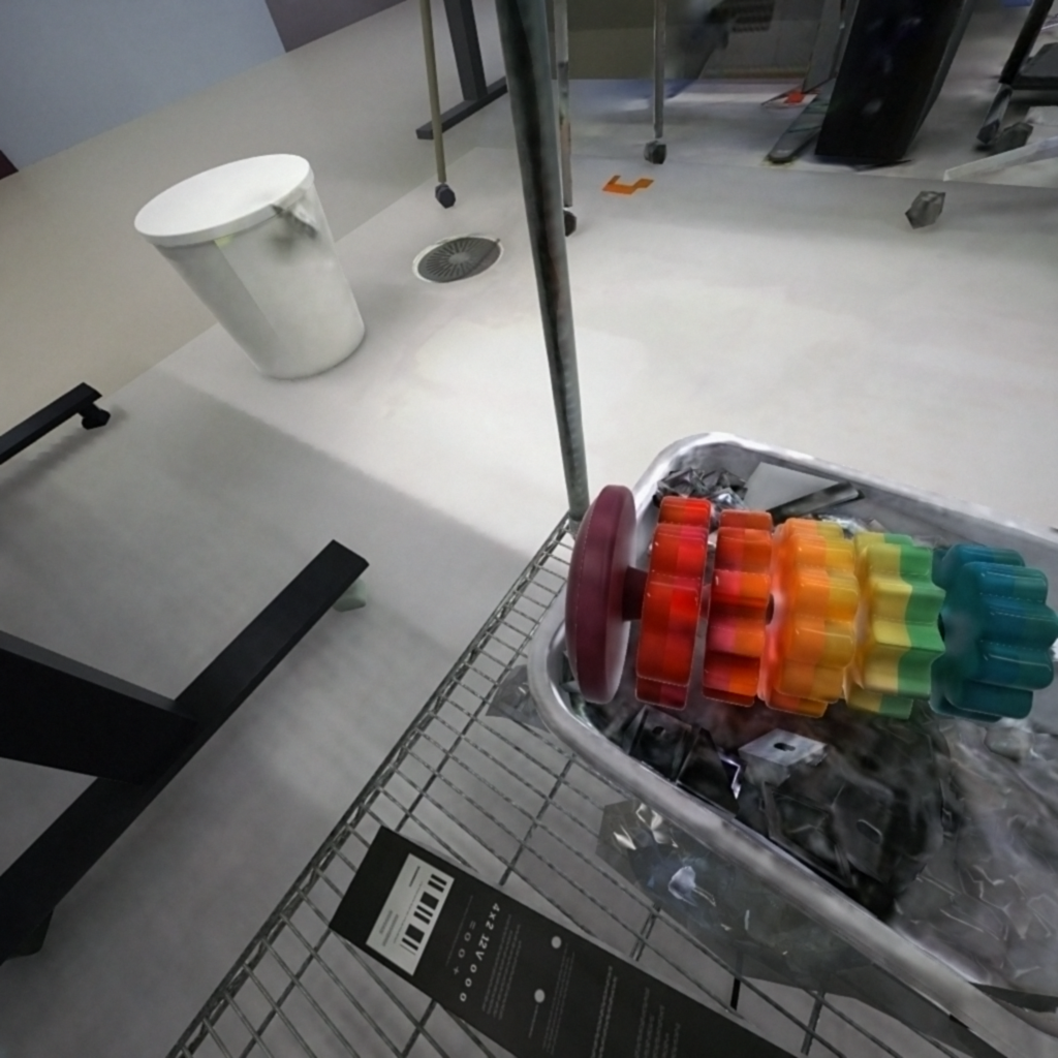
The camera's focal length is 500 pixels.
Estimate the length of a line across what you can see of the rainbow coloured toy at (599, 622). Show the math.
Real span ≈ 14.1 cm
Edge pixels: (588, 701), (621, 485)
Span in pixels = √((621 − 588)² + (701 − 485)²) = 219 px
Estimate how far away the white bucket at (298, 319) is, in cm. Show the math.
Real span ≈ 28.6 cm
Edge pixels: (195, 294), (336, 247)
Span in pixels = √((336 − 195)² + (294 − 247)²) = 149 px
Depth = focal length × real span / span in pixels = 500 × 28.6 / 149 = 96.0 cm
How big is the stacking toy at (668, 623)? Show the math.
Real span ≈ 13.0 cm
Edge pixels: (657, 704), (687, 497)
Span in pixels = √((687 − 657)² + (704 − 497)²) = 209 px
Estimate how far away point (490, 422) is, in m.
0.940
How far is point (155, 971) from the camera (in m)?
0.524
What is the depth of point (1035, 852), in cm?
28.3
